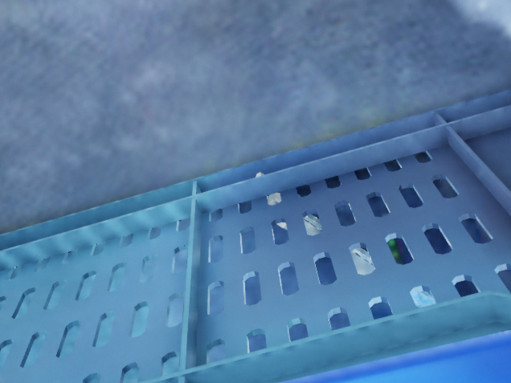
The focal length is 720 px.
How far left/right must the TCP travel to sit in line with point column 405, row 226? No need to be exact.
0.10 m to the right or so.
How far left/right must the TCP travel to sit in line with point column 342, row 246? No need to be exact.
0.06 m to the right or so.
How far left/right must the TCP travel to sit in line with point column 37, row 318? No need to be exact.
0.10 m to the left or so.
What is the projected distance from the fingertips to point column 37, row 318 along the approach direction? No need to be exact.
Roughly 0.24 m.
distance camera point column 405, row 226
No need to be exact.
I'd estimate 0.37 m.
What's the depth to point column 342, row 246? No need to be exact.
I'd say 0.37 m.
